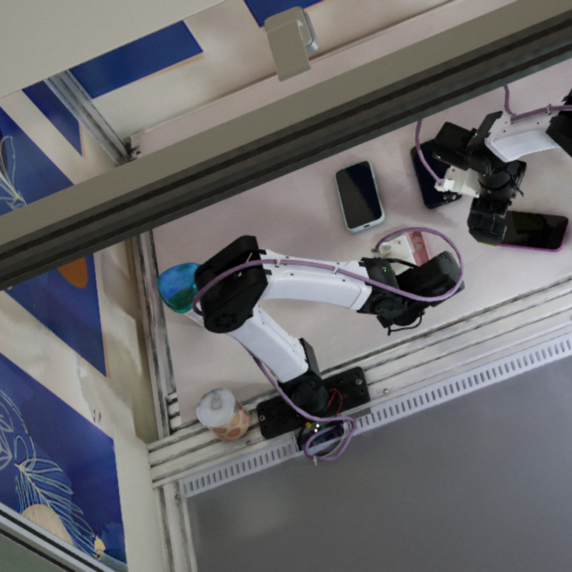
1. I'd like to know the width of the cylindrical container near (222, 422). Answer in m. A rough figure will do.
~0.1 m
2. Confirm or deny: the phone near (355, 181) is wider than 0.04 m. True or false?
true
3. What's the distance from my viewpoint to the phone near (355, 181), in m? A rough figure will do.
~2.3 m
4. How far into the scene is the cylindrical container near (222, 422), counting from the camera, in m? A rough figure will do.
~2.1 m
